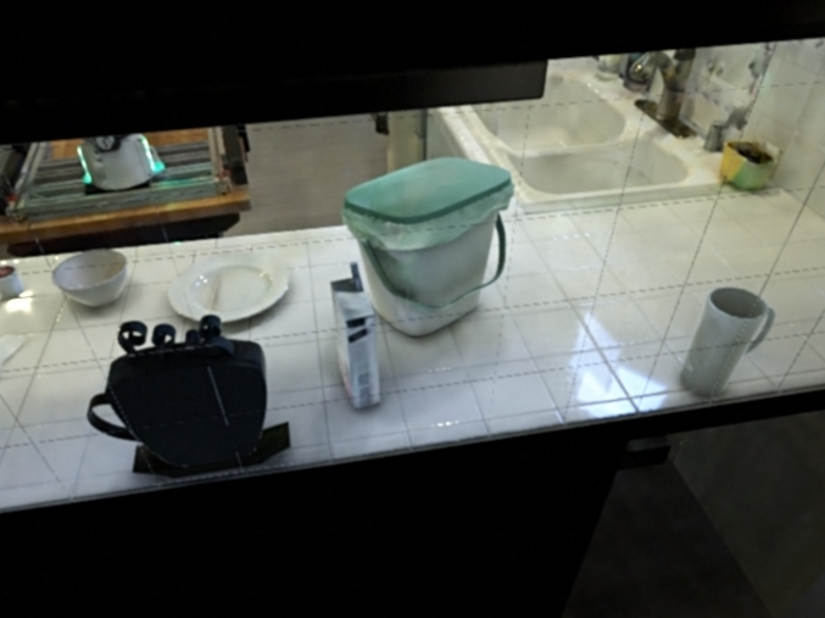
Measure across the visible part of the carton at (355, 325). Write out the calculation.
Real span ≈ 18.8 cm
Edge pixels: (350, 278), (365, 406)
Span in the image = √((365 − 350)² + (406 − 278)²) = 129 px
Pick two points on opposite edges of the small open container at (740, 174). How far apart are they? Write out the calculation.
Real span ≈ 11.7 cm
Edge pixels: (724, 151), (766, 179)
Span in the image = √((766 − 724)² + (179 − 151)²) = 50 px
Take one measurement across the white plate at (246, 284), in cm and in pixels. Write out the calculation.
Real span ≈ 21.2 cm
Edge pixels: (169, 287), (287, 287)
Span in the image = 287 − 169 = 118 px
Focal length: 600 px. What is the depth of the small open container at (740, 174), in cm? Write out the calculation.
Distance from the camera = focal length × real span / span in the image = 600 × 11.7 / 50 = 140.4 cm
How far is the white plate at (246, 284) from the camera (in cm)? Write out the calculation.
Distance from the camera = focal length × real span / span in the image = 600 × 21.2 / 118 = 107.8 cm
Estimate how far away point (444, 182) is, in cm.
87.4
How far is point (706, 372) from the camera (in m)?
0.856
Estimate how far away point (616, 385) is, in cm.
90.2
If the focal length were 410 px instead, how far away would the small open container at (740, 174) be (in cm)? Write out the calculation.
Distance from the camera = focal length × real span / span in the image = 410 × 11.7 / 50 = 95.9 cm
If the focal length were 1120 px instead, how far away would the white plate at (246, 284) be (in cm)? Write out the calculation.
Distance from the camera = focal length × real span / span in the image = 1120 × 21.2 / 118 = 201.2 cm
